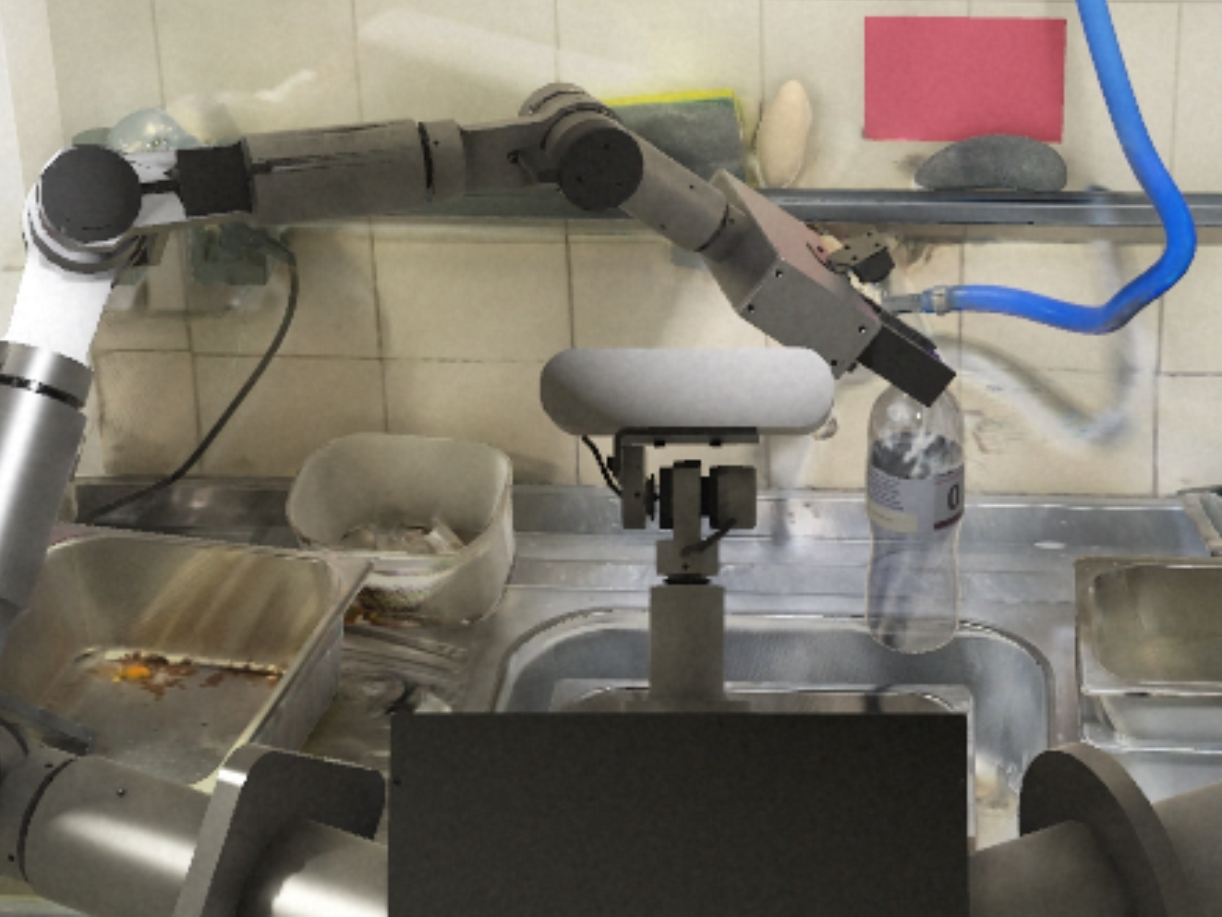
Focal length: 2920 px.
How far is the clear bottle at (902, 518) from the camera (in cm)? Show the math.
Real size ≈ 6.1 cm
Edges: (867, 517), (960, 521)
Apparent size = √((960 - 867)² + (521 - 517)²) = 93 px
Depth = focal length × real size / apparent size = 2920 × 6.1 / 93 = 191.5 cm
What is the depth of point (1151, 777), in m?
1.983
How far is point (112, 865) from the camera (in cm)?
153.7
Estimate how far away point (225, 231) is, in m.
2.227
